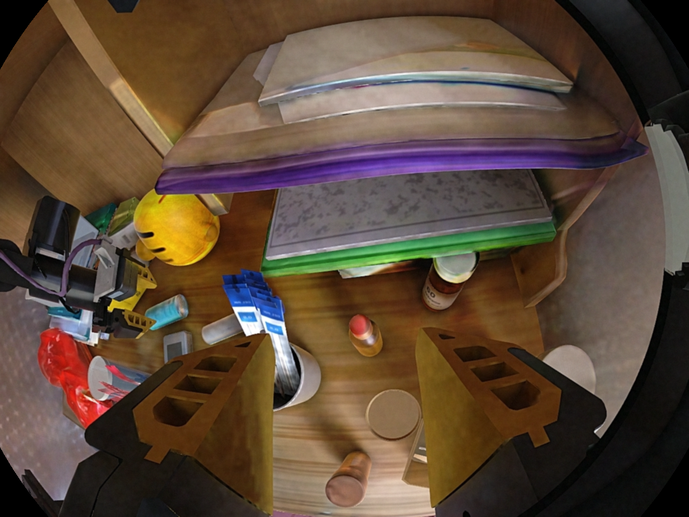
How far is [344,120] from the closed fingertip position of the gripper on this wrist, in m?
0.121

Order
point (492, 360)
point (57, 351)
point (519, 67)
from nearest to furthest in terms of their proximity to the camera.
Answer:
point (492, 360)
point (519, 67)
point (57, 351)

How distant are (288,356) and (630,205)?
1.234 feet

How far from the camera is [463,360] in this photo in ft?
0.244

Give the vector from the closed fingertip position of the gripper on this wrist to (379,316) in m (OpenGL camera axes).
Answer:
(0.044, -0.043, -0.236)

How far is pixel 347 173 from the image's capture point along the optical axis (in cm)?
13.6

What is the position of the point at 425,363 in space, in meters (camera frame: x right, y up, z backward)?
(0.027, -0.035, -0.084)

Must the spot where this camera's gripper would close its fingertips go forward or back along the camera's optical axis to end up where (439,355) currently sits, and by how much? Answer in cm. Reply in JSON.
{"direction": "back", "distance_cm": 2.5}

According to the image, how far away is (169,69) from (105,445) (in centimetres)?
21.6

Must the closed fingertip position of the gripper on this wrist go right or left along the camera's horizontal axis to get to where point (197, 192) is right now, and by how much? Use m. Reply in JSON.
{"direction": "left", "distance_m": 0.087}

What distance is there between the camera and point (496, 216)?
21.4 centimetres

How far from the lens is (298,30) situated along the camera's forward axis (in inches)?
9.23

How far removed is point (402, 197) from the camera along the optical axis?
0.844 ft

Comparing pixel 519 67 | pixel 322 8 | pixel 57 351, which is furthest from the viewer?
pixel 57 351

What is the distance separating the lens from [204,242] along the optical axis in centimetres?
36.9

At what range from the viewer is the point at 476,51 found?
156 millimetres

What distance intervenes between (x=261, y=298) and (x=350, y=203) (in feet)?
0.450

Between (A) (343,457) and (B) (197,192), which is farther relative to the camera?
(A) (343,457)

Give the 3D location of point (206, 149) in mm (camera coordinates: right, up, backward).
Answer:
(-84, 66, -142)

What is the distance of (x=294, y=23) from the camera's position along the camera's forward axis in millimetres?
226

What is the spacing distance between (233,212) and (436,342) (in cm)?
45.4

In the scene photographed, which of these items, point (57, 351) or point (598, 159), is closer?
point (598, 159)

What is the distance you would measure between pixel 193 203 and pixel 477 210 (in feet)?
1.153

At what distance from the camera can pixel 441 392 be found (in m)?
0.066

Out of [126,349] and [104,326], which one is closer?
[104,326]

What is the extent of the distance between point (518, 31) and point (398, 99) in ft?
0.680

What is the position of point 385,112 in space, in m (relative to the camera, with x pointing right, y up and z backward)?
(0.024, 0.086, -0.143)
